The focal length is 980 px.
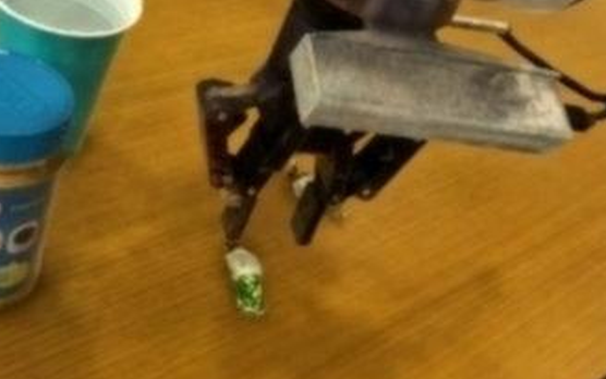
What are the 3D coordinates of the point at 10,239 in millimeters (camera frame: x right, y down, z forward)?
(-154, 26, 507)

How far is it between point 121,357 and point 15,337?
2.34 inches

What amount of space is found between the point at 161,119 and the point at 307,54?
32.4 cm

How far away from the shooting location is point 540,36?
105.9 cm

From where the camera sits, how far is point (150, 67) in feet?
2.542

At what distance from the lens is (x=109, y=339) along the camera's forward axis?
55.7 centimetres

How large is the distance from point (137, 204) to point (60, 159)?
0.149 meters

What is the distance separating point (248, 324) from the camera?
1.976ft

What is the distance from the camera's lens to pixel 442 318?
666mm

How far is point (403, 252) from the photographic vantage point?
0.706 m

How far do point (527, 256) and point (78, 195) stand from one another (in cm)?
34.2

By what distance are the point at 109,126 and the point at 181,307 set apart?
0.567 ft

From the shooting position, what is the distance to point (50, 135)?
47.6 cm

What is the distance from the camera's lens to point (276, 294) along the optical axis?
630mm

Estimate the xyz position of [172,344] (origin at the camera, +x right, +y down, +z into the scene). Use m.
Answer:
(-0.077, 0.091, 0.570)

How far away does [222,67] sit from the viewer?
809mm

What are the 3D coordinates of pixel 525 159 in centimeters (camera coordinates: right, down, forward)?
(19.3, -2.6, 85.8)

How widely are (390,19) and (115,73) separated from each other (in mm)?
344
